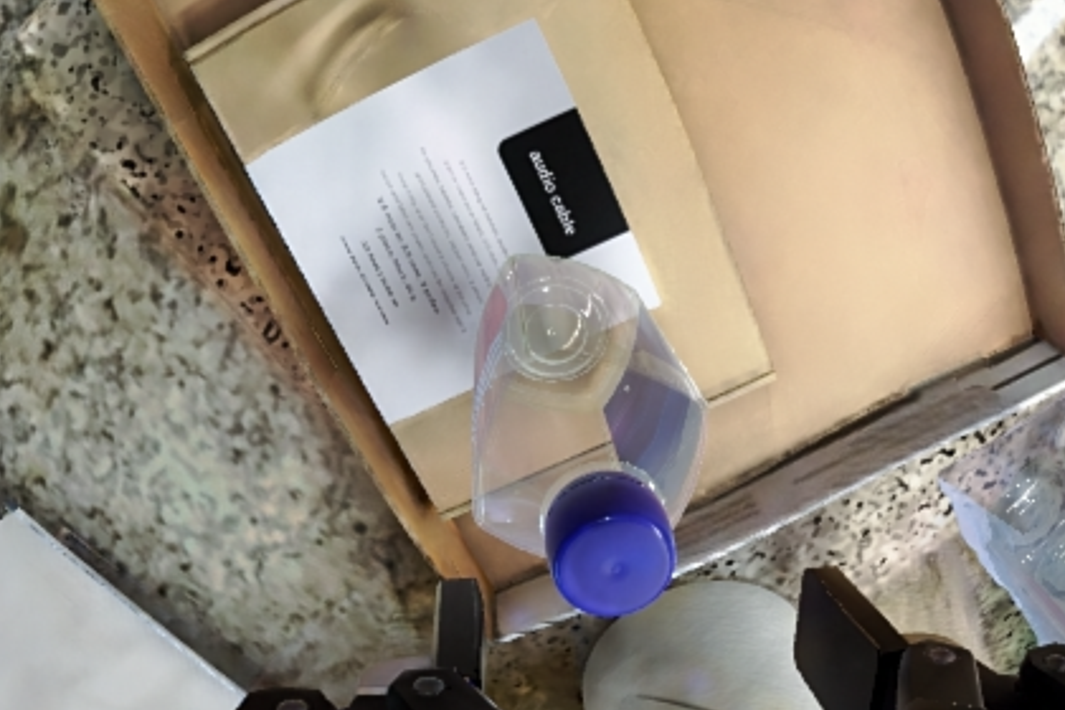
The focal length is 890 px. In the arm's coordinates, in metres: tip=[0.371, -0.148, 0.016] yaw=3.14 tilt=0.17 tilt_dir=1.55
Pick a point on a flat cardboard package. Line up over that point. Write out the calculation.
Flat cardboard package: pixel (518, 135)
Where the gripper would land: (619, 528)
Offset right in the image ≈ -0.014 m
Offset up in the image ≈ 0.069 m
Image right, in the arm's axes = (cos(yaw), sin(yaw)) = (cos(3.14), sin(3.14)) = (-1.000, 0.002)
Image up, in the arm's axes = (-sin(yaw), cos(yaw)) = (-0.002, -1.000)
Move = offset right × image right + offset up × image up = -0.014 × (-1.000, 0.002) + 0.069 × (-0.002, -1.000) = (0.014, -0.069) m
New position = tip + move = (0.371, -0.148) + (0.014, -0.069) = (0.385, -0.217) m
Length of the move = √(0.014² + (-0.069)²) = 0.070 m
Lined up before moving (within 0.02 m)? 0.070 ≥ 0.02, so no
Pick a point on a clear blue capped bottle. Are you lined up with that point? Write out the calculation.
Clear blue capped bottle: pixel (584, 356)
Where the gripper would land: (619, 528)
Offset right in the image ≈ -0.003 m
Offset up in the image ≈ 0.022 m
Image right, in the arm's axes = (cos(yaw), sin(yaw)) = (cos(3.14), sin(3.14)) = (-1.000, 0.002)
Image up, in the arm's axes = (-sin(yaw), cos(yaw)) = (-0.002, -1.000)
Move = offset right × image right + offset up × image up = -0.003 × (-1.000, 0.002) + 0.022 × (-0.002, -1.000) = (0.003, -0.022) m
New position = tip + move = (0.371, -0.148) + (0.003, -0.022) = (0.374, -0.170) m
Length of the move = √(0.003² + (-0.022)²) = 0.022 m
Lined up (within 0.02 m)? 0.022 ≥ 0.02, so no
